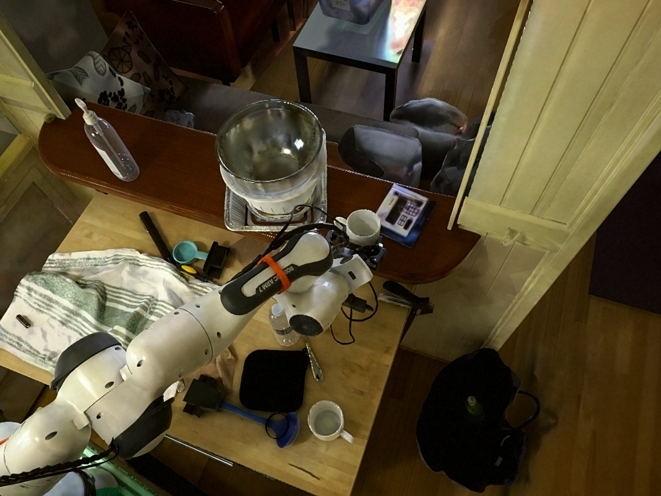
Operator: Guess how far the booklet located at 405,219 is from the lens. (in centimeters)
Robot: It's 134 cm away.
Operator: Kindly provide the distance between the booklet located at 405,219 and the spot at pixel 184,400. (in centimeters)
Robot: It comes to 72 cm.
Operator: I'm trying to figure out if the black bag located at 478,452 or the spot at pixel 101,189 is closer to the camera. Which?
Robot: The spot at pixel 101,189 is closest.
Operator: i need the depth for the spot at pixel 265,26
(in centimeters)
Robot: 278 cm, roughly.
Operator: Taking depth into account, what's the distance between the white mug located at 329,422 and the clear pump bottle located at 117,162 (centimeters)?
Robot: 88 cm or so.
